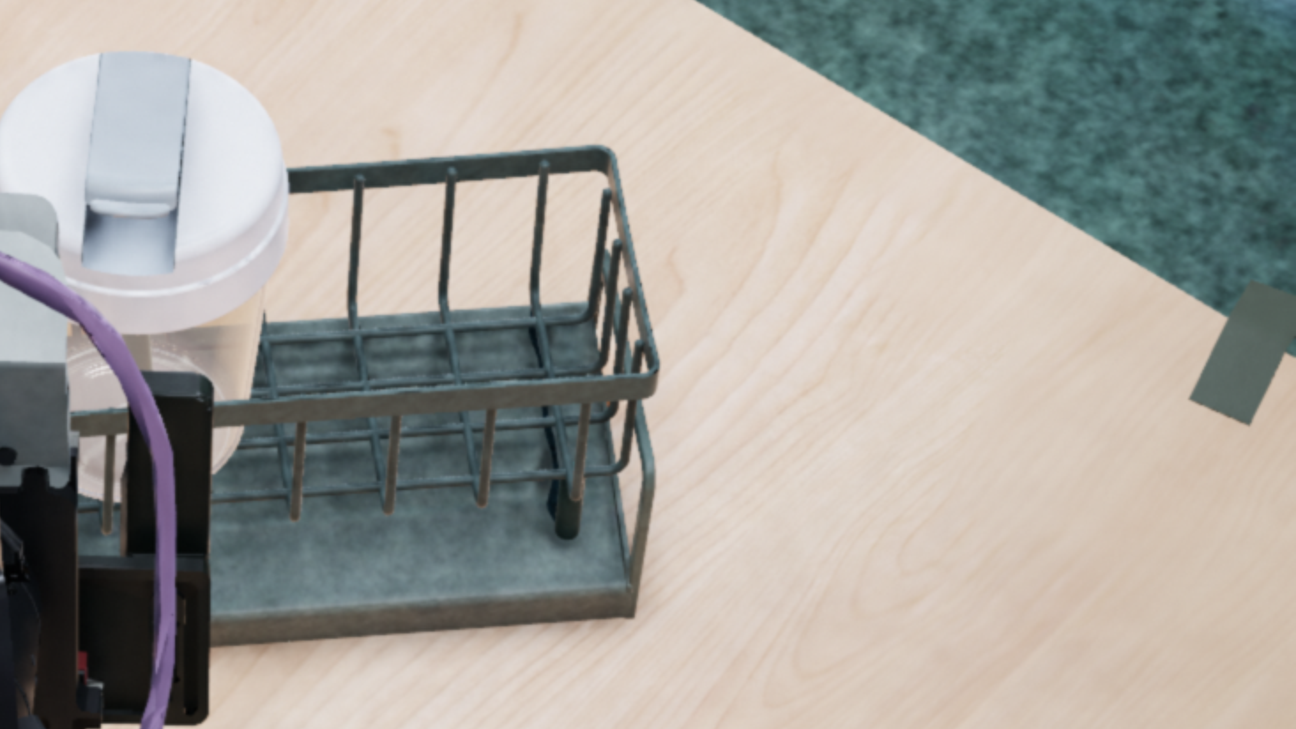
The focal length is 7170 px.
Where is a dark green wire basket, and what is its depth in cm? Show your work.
Position in the image: (370, 460)
Opposite edges: (411, 159), (443, 629)
Size in pixels = sqrt((443 - 411)^2 + (629 - 159)^2) = 471 px
Real size ≈ 13.6 cm
Depth = focal length * real size / size in pixels = 7170 * 13.6 / 471 = 207.0 cm
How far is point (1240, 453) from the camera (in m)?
2.130
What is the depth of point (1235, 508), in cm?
211.6
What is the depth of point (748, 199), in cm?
218.8
